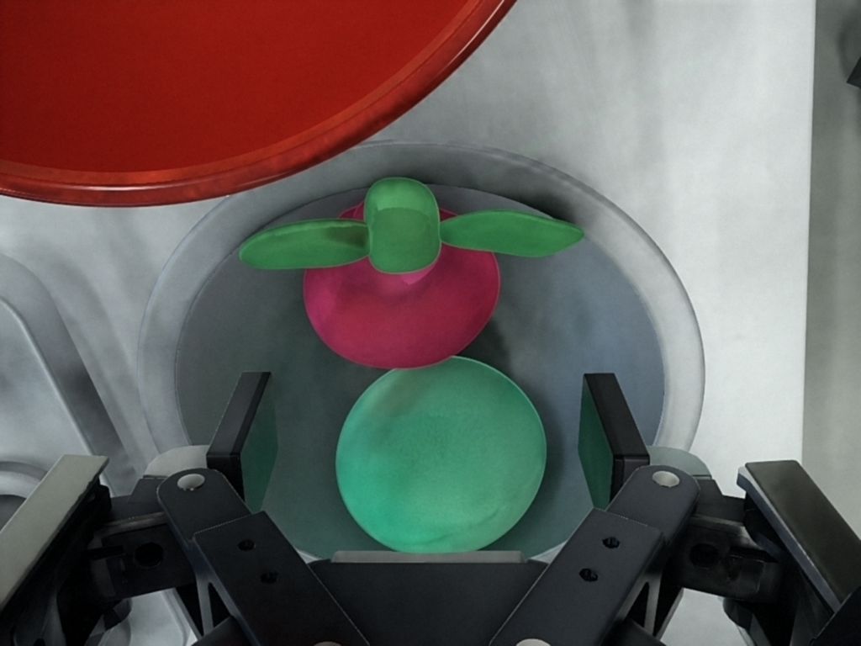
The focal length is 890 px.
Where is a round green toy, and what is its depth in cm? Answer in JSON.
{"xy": [474, 439], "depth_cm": 26.5}
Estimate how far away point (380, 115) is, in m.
0.14
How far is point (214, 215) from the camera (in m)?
0.23
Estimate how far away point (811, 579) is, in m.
0.13
